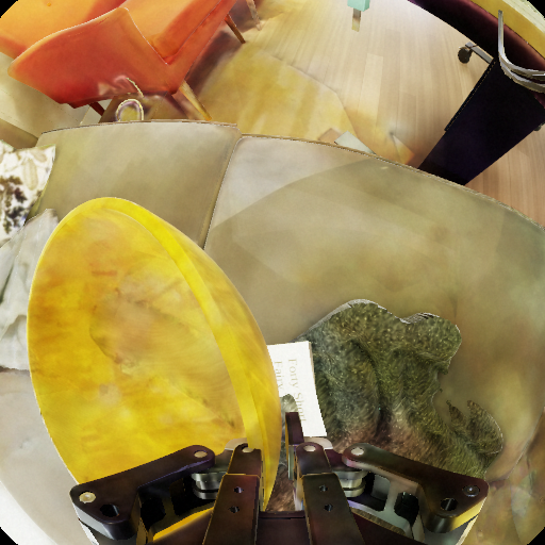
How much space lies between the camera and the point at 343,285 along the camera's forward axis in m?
0.361

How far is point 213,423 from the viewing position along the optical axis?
8.74 inches

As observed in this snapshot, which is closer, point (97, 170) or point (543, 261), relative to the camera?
point (543, 261)

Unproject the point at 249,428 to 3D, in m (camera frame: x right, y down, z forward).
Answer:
(-0.009, 0.061, 0.087)

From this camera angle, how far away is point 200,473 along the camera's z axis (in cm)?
7.3

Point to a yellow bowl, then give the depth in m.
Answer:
[105,380], 0.242 m

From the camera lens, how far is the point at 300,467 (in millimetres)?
72

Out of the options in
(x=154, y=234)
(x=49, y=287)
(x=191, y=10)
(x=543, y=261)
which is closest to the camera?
(x=154, y=234)

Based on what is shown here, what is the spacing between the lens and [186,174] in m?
0.429

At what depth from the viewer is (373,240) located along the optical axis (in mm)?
357

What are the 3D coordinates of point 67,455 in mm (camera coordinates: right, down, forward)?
(-213, 189, 157)

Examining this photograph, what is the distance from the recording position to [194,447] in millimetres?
83

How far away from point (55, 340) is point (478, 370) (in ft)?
1.980

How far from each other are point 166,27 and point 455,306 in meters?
1.027

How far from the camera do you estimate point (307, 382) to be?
296 millimetres

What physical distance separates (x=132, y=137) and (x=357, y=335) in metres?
0.583

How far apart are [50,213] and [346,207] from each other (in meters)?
0.673

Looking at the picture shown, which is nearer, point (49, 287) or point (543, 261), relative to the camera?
point (49, 287)
